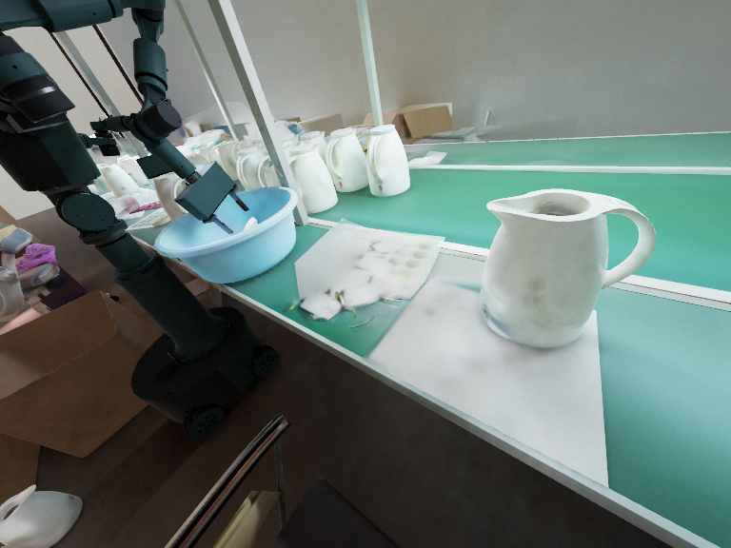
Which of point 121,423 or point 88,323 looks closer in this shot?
point 121,423

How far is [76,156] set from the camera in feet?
2.261

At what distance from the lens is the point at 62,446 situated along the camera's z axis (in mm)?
1087

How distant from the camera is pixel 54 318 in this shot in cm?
139.1

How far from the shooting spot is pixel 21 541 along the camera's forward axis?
85.9cm

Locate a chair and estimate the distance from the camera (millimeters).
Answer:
[327,524], 472 millimeters

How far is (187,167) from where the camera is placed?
64.7 cm

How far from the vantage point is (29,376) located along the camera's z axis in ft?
4.256

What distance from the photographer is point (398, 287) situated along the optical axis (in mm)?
543

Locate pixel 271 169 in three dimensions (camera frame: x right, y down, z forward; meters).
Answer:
(-0.347, -0.386, 0.960)

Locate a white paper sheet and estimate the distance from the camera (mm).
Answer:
(435, 360), 400 mm

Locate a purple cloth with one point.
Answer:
[46,254]

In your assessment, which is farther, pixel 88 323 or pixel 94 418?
pixel 88 323

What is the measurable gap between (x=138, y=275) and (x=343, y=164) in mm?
828

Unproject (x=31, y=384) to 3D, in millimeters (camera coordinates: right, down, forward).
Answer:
(-1257, 418, 977)

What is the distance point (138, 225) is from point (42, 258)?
1153 millimetres

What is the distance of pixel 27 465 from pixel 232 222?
57.79 inches

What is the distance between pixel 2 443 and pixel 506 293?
201.5 cm

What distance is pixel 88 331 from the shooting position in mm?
1501

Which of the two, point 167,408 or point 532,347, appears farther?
point 167,408
